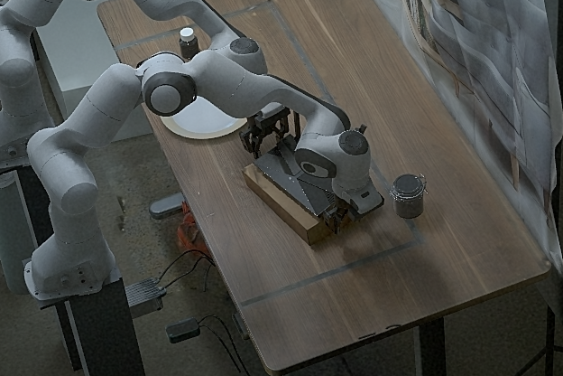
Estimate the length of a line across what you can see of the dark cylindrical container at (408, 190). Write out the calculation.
Real span ~ 11.2 cm
Edge pixels: (408, 173), (408, 218)
Span in pixels = 218 - 173 = 45 px
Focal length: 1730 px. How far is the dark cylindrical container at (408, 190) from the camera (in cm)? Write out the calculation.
Distance = focal length * real span / span in pixels = 1730 * 11.2 / 45 = 430.6 cm
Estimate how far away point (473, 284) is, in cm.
416.3
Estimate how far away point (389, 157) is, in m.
4.491
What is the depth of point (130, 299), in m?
4.859
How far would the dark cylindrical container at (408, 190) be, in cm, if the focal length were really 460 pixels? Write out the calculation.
Distance = focal length * real span / span in pixels = 460 * 11.2 / 45 = 114.5 cm
